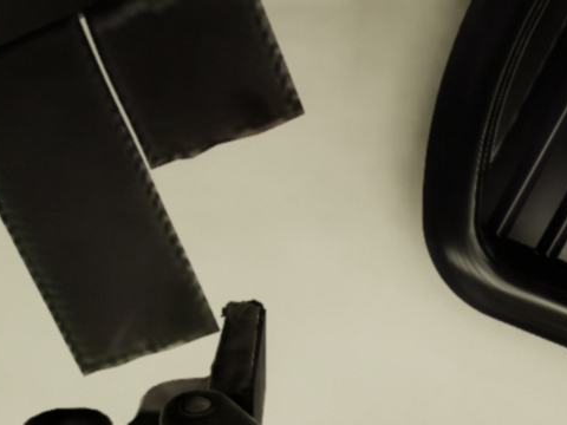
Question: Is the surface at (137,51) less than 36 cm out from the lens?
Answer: yes

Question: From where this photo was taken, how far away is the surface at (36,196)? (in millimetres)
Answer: 229 mm

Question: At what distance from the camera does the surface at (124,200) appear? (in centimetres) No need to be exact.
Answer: 23 cm

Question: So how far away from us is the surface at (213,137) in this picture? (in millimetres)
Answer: 220 mm

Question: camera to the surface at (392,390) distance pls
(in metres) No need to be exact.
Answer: 0.25 m

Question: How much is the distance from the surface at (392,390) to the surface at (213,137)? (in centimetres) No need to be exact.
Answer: 10 cm

